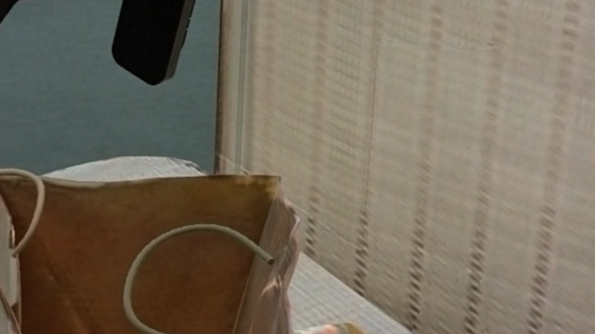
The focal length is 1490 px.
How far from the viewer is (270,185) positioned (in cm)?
78.1

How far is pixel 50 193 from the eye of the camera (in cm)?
77.0

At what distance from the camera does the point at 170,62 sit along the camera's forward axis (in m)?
0.48

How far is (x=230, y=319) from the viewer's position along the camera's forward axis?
32.24 inches

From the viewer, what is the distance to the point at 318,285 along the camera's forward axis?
4.046ft

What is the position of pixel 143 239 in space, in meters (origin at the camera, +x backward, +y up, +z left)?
(-0.784, -0.038, 0.081)

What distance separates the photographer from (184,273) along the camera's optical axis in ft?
2.62

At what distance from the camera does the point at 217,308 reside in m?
0.81

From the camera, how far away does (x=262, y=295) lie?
75.9 cm

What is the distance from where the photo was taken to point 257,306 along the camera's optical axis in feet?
2.52

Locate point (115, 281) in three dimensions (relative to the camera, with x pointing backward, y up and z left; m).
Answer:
(-0.793, -0.061, 0.097)

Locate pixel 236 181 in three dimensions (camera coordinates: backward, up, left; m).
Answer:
(-0.779, -0.007, 0.032)
